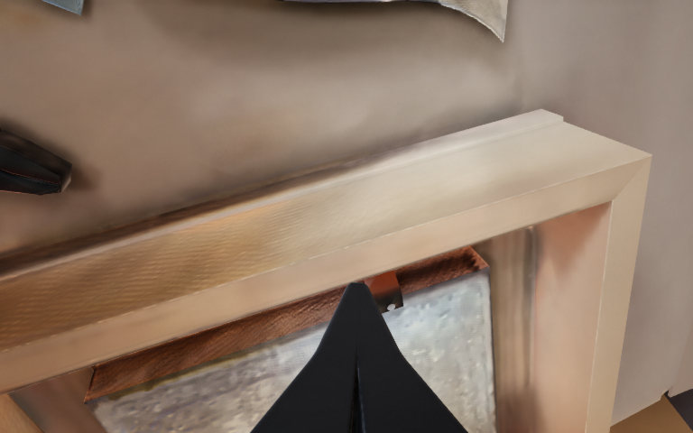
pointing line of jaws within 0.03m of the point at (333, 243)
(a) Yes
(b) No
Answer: a
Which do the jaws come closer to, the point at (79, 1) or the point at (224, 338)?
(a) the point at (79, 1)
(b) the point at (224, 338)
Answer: b
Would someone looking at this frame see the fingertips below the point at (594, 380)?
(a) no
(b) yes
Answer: a
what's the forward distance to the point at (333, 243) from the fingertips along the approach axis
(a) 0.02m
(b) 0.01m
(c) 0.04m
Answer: c
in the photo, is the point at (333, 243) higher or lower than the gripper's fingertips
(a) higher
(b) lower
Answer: a
